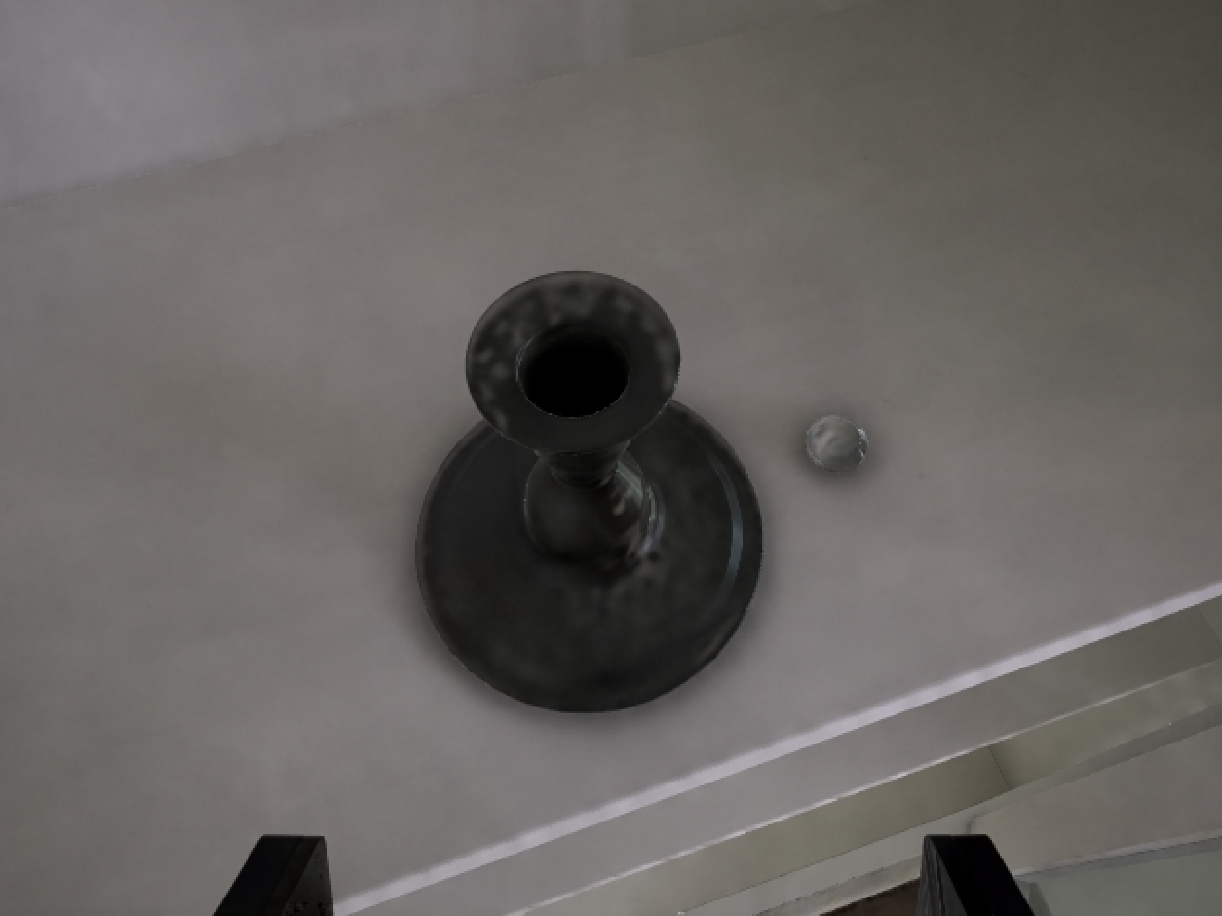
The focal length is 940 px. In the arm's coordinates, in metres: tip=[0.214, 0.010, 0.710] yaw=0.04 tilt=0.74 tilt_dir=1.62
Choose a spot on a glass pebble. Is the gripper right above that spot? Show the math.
Glass pebble: pixel (837, 443)
Going straight down, the gripper lands: below the image
Error right in the image ~ 0.060 m
Error up in the image ~ 0.117 m
Image right, in the arm's axes = (cos(yaw), sin(yaw)) = (cos(0.04), sin(0.04)) = (0.999, 0.040)
Image up, in the arm's axes = (-sin(yaw), cos(yaw)) = (-0.040, 0.999)
Move = error right * image right + error up * image up = 0.060 * (0.999, 0.040) + 0.117 * (-0.040, 0.999) = (0.055, 0.119) m
Goal = tip + move = (0.214, 0.010) + (0.055, 0.119) = (0.269, 0.129) m
Length of the move = sqrt(0.055**2 + 0.119**2) = 0.131 m
Lined up (within 0.02 m)? 0.131 >= 0.02, so no
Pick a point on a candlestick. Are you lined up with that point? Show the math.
Candlestick: pixel (593, 464)
Going straight down, the gripper lands: below the image
Error right in the image ~ -0.007 m
Error up in the image ~ 0.079 m
Image right, in the arm's axes = (cos(yaw), sin(yaw)) = (cos(0.04), sin(0.04)) = (0.999, 0.040)
Image up, in the arm's axes = (-sin(yaw), cos(yaw)) = (-0.040, 0.999)
Move = error right * image right + error up * image up = -0.007 * (0.999, 0.040) + 0.079 * (-0.040, 0.999) = (-0.010, 0.079) m
Goal = tip + move = (0.214, 0.010) + (-0.010, 0.079) = (0.204, 0.089) m
Length of the move = sqrt((-0.010)**2 + 0.079**2) = 0.080 m
Lined up (within 0.02 m)? 0.080 >= 0.02, so no
